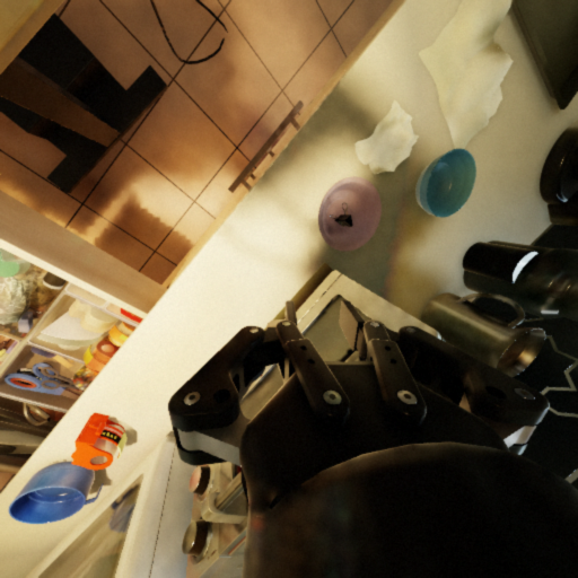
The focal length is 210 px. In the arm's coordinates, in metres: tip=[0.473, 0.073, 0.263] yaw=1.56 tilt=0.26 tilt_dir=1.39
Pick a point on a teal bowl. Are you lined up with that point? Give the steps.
Teal bowl: at (453, 166)
Where the gripper would land: (264, 250)
Error right in the picture ~ 0.361 m
Error up in the picture ~ 0.151 m
Picture right, in the arm's axes = (cos(yaw), sin(yaw)) = (cos(1.56), sin(1.56)) = (0.011, 1.000)
Picture up, in the arm's axes = (-sin(yaw), cos(yaw)) = (-1.000, 0.011)
Move = error right * picture right + error up * picture up = 0.361 * (0.011, 1.000) + 0.151 * (-1.000, 0.011) = (-0.147, 0.363) m
New position = tip + move = (0.473, 0.073) + (-0.147, 0.363) = (0.326, 0.436) m
Distance to move = sqrt((-0.147)**2 + 0.363**2) = 0.392 m
Lined up (within 0.02 m)? 0.392 >= 0.02, so no
